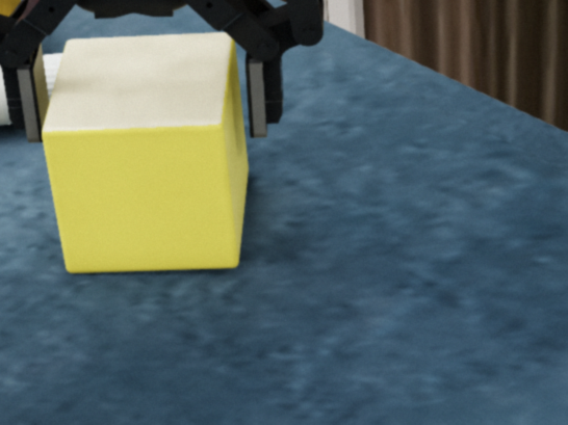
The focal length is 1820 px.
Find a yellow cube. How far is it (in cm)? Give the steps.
Location: (182, 159)
Opposite edges: (139, 36), (150, 271)
Apparent span = sqrt((150 - 139)^2 + (271 - 36)^2) = 235 px
True span: about 9.9 cm
Depth = focal length * true span / apparent span = 1820 * 9.9 / 235 = 76.7 cm
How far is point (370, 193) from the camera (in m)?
0.786
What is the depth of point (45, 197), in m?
0.806
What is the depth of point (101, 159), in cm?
72.2
